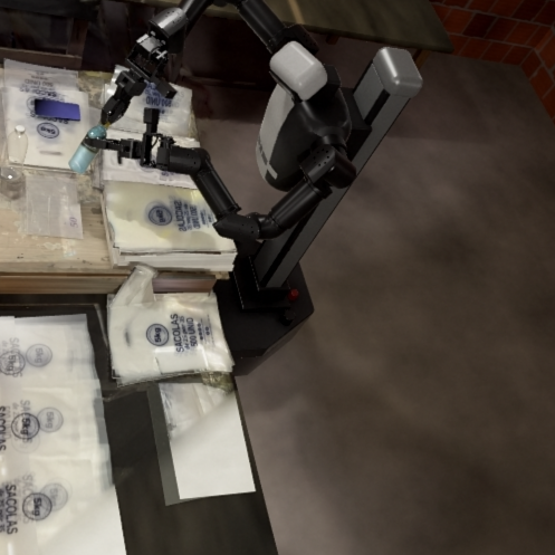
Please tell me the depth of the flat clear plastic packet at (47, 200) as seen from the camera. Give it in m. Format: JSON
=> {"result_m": 2.32}
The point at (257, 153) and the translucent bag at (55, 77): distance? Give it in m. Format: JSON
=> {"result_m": 0.82}
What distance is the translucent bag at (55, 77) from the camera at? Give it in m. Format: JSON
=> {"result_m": 2.61}
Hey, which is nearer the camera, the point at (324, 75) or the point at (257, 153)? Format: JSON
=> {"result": "point at (324, 75)"}
